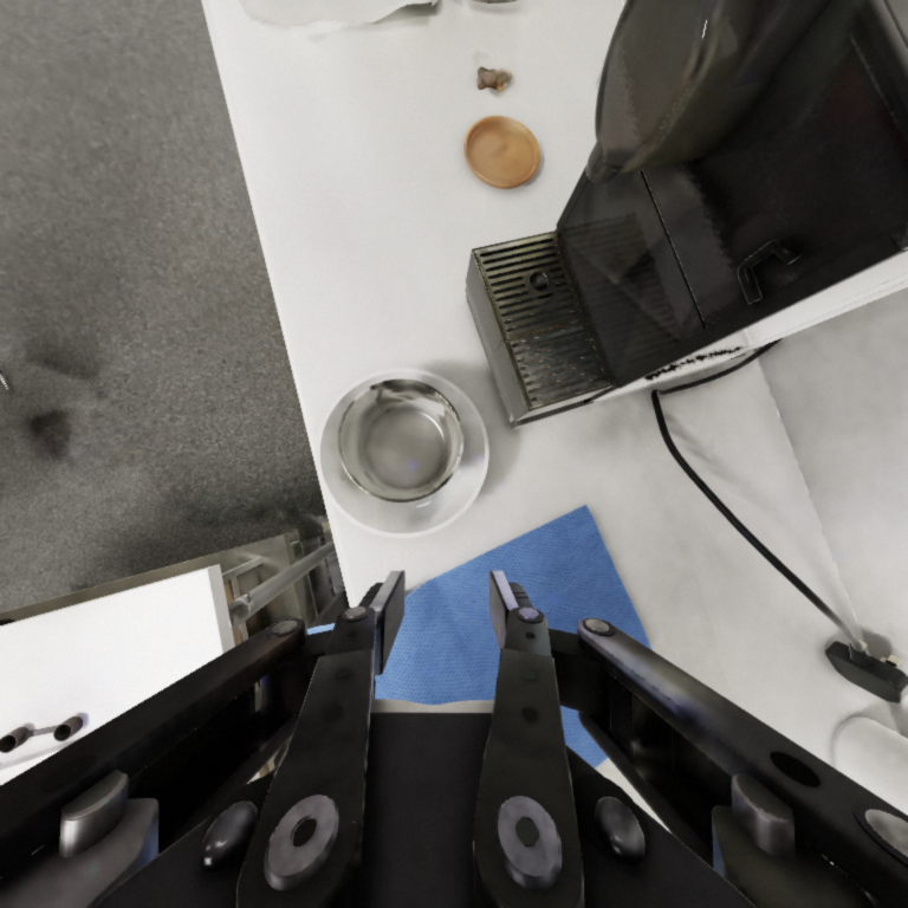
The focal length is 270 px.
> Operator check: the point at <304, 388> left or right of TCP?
Left.
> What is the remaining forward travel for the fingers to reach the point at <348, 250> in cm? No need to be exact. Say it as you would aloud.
Eighteen centimetres.
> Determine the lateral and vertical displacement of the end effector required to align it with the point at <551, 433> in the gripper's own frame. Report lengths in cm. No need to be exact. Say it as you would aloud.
Twelve centimetres to the right / ten centimetres up.
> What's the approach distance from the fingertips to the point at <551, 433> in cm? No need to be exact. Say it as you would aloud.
Nineteen centimetres.
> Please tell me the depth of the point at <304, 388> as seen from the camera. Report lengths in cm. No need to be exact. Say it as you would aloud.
Thirty centimetres.
